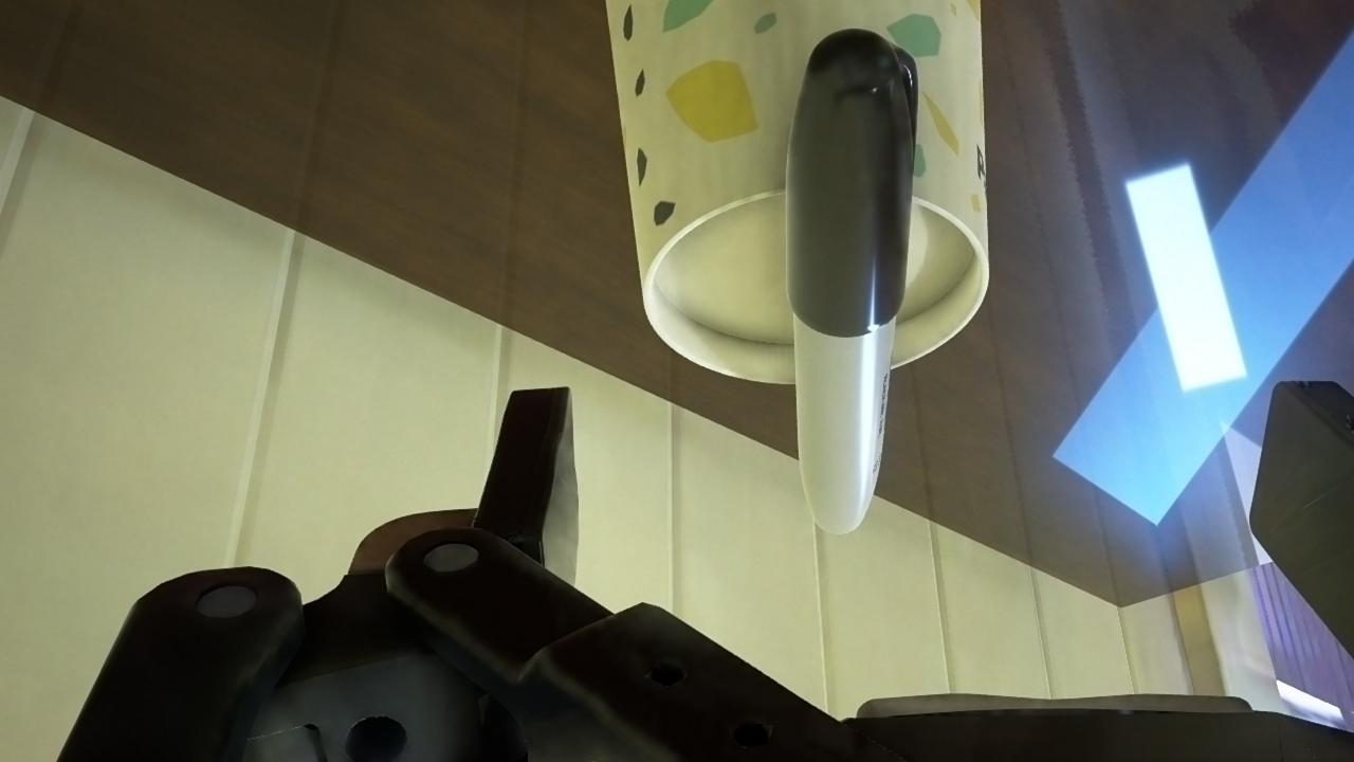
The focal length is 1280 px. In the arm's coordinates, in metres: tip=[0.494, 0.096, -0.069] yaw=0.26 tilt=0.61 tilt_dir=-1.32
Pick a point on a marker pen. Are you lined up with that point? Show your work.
Marker pen: pixel (848, 375)
Spot straight below the gripper: (884, 270)
Gap right in the picture ≈ -0.001 m
Gap up in the picture ≈ -0.029 m
Picture right, in the arm's axes = (cos(yaw), sin(yaw)) = (cos(0.26), sin(0.26)) = (0.966, 0.257)
Picture up, in the arm's axes = (-sin(yaw), cos(yaw)) = (-0.257, 0.966)
Move = gap right × picture right + gap up × picture up = -0.001 × (0.966, 0.257) + (-0.029) × (-0.257, 0.966) = (0.006, -0.028) m
New position = tip + move = (0.494, 0.096) + (0.006, -0.028) = (0.500, 0.068) m
Distance to move = √(0.006² + (-0.028)²) = 0.029 m
Lined up (within 0.02 m)? 0.029 ≥ 0.02, so no
